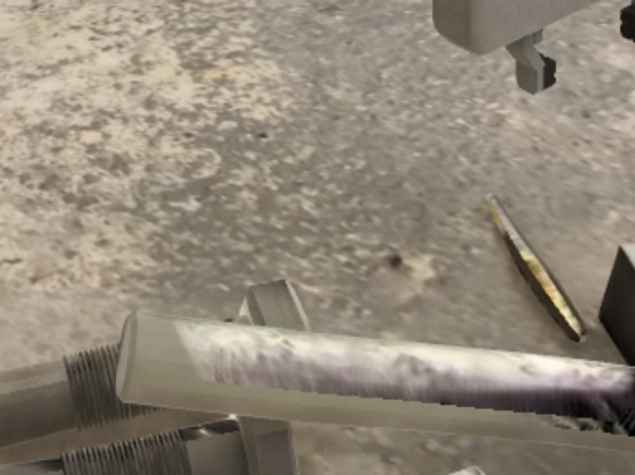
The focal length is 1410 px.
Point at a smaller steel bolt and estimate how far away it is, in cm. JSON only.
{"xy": [35, 389], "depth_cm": 79.0}
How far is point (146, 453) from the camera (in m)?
0.760
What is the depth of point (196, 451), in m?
0.759
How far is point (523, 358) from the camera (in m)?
0.761
